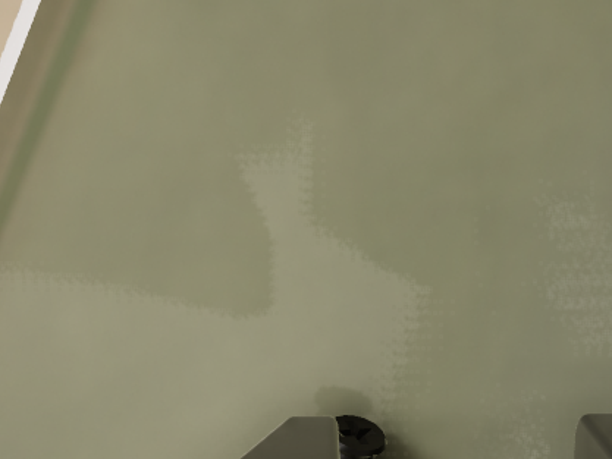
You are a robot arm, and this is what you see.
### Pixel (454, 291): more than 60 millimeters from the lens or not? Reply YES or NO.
YES

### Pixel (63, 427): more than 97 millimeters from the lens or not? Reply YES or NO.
YES

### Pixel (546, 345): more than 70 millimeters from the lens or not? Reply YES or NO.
YES

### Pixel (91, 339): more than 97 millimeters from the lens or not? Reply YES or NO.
YES

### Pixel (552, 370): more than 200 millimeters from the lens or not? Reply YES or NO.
NO

